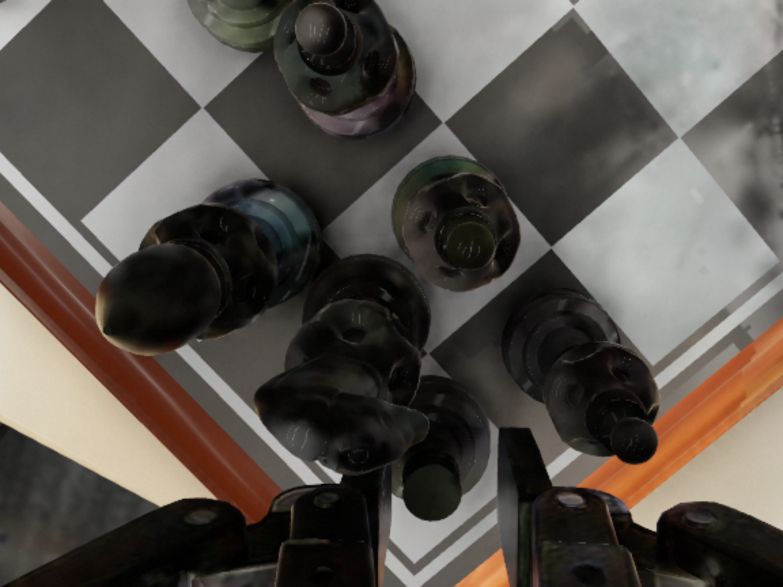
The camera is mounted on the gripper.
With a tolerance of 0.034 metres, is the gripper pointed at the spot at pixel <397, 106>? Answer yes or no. no
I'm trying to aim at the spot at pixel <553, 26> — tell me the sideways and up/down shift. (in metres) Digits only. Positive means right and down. (+0.025, -0.097)
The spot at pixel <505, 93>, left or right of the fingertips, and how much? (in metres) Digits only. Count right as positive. +0.014
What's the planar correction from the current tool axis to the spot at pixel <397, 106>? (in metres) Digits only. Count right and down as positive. (-0.010, -0.078)
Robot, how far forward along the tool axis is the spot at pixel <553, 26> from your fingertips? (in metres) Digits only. 0.026
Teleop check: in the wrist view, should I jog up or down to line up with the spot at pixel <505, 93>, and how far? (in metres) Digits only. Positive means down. -0.082
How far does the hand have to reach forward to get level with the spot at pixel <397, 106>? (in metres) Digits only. 0.016
